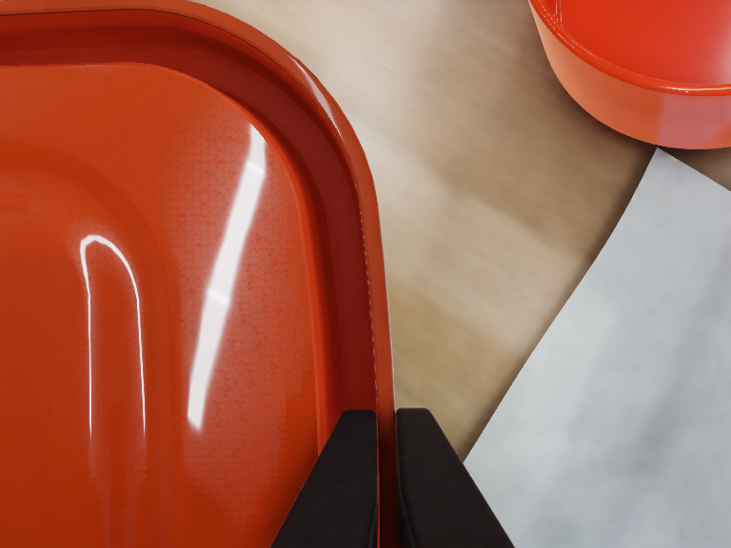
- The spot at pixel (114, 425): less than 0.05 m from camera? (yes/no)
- No.
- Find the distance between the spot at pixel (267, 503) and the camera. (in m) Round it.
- 0.10 m.
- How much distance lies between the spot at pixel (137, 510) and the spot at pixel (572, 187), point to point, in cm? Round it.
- 12 cm.
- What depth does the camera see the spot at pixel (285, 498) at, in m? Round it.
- 0.10 m.
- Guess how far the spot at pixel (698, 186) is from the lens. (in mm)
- 170 mm.
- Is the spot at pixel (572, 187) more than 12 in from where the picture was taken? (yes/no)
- No.
